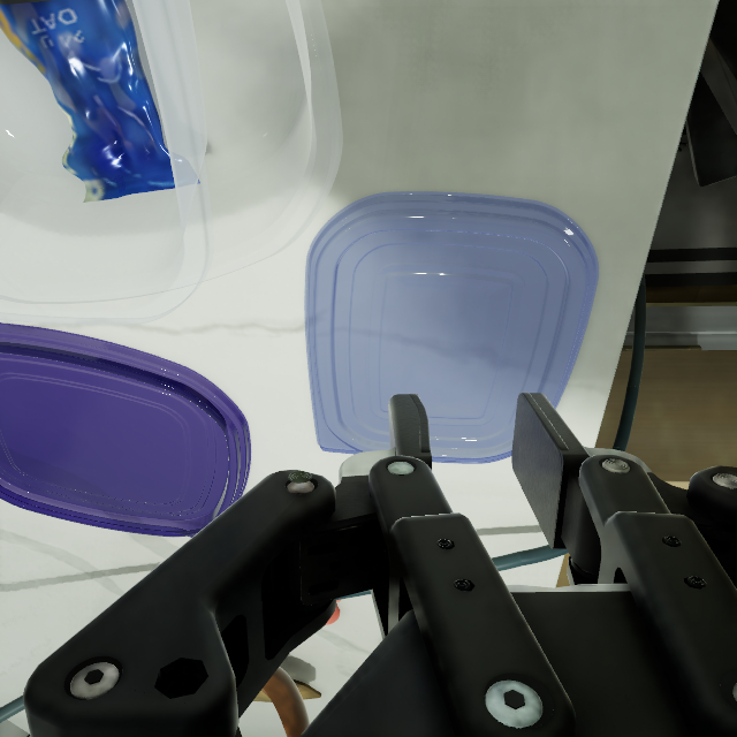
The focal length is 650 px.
What depth would a depth sensor at the camera report for pixel <491, 124>? -> It's about 22.0 cm away.
Depth estimate for pixel <430, 189>, please. -> Depth: 23.9 cm.
Need to know if pixel <380, 466> is further from the camera than pixel <477, 59>. Answer yes or no. -> No
Of pixel <479, 136> and pixel <578, 583>, which has the smaller depth? -> Closer: pixel <578, 583>
From where this photo was taken, how far away is pixel <37, 612>? -> The depth is 56.6 cm.
